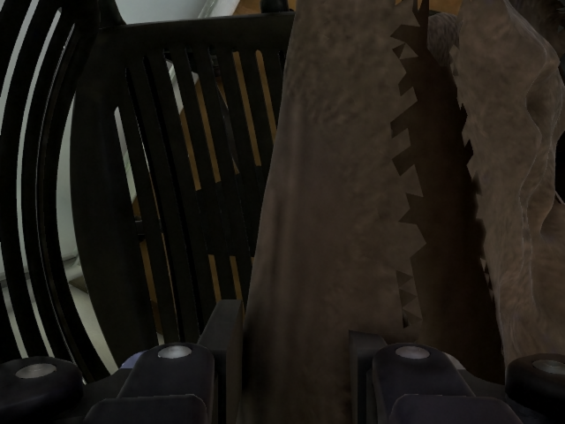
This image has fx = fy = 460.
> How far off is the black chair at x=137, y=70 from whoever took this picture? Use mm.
517
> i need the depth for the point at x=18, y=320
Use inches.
13.5
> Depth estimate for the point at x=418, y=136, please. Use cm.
12.1
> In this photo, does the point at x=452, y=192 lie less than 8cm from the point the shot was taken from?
no
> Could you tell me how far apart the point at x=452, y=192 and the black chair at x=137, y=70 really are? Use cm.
46.7
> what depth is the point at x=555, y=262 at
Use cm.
17.3
